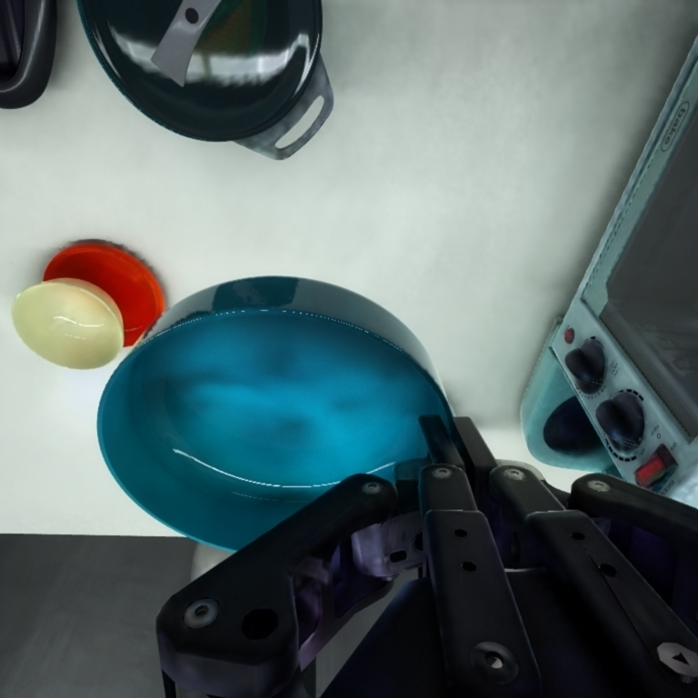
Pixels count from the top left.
Prompt: Work out which of the surface at x=301, y=167 and the small cream bowl at x=51, y=326 is closer to the camera.
Response: the surface at x=301, y=167

Prompt: how far apart the surface at x=433, y=227 and the small cream bowl at x=51, y=326
Response: 0.321 m

Prompt: The surface at x=240, y=522 further away than the surface at x=99, y=552?
Response: no

Prompt: From this vantage point, how far off is the surface at x=455, y=620?
Response: 0.072 m

Prompt: So how far away from us is the surface at x=184, y=214 in this picture?
Response: 0.374 m

Prompt: Say which is more distant from the camera: the surface at x=433, y=227 or the surface at x=581, y=689.
Response: the surface at x=433, y=227

